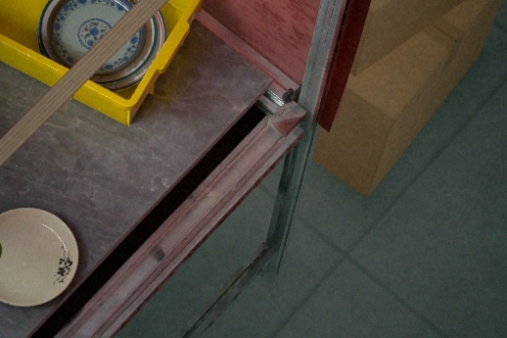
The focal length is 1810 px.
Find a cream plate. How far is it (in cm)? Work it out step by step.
Location: (27, 255)
Endpoints: (25, 207), (25, 306)
Apparent size = 306 - 207 = 99 px
Real size ~ 15.0 cm
Distance = focal length * real size / apparent size = 1810 * 15.0 / 99 = 274.2 cm
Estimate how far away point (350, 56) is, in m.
2.61
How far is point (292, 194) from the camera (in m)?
3.04
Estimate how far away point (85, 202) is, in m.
2.66
